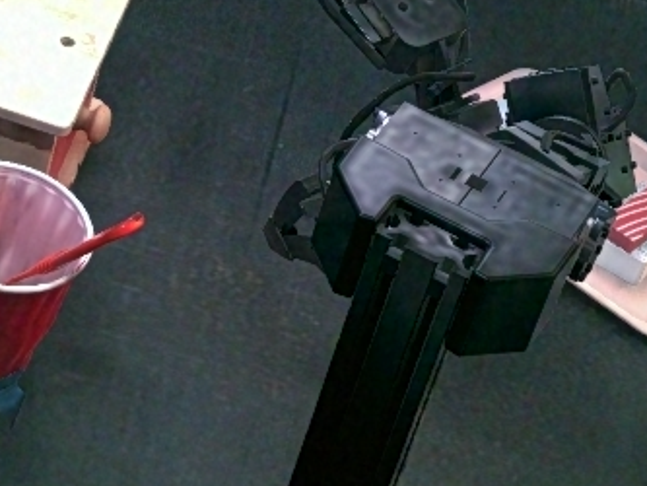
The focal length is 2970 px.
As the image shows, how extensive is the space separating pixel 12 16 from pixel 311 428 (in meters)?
0.62

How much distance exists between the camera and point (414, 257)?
3.714 ft

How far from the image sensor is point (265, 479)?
168.5 centimetres

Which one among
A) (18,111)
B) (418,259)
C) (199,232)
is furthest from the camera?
(199,232)

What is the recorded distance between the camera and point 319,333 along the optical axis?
5.845ft

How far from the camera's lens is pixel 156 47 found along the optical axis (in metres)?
1.94

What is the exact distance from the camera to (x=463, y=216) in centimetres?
114.6

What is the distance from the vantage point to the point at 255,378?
5.714 ft

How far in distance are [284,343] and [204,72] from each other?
24.2 cm

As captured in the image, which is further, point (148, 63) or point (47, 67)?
point (148, 63)

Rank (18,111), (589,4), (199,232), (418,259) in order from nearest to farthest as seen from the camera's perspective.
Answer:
(418,259), (18,111), (199,232), (589,4)

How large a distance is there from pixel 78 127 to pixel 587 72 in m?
0.48

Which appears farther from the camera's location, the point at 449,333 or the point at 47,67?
the point at 47,67

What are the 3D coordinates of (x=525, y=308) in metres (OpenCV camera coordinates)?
(0.077, 0.025, 1.140)

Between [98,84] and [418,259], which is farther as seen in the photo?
[98,84]

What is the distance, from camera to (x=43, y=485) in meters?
1.64

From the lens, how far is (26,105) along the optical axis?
1.70 meters

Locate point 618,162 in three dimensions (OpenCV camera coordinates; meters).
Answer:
(0.142, -0.039, 1.435)

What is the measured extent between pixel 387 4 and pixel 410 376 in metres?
0.40

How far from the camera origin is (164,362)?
1733mm

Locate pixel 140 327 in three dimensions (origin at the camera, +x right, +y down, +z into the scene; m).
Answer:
(-0.107, 0.050, 1.749)

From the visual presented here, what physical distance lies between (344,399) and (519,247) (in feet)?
0.34
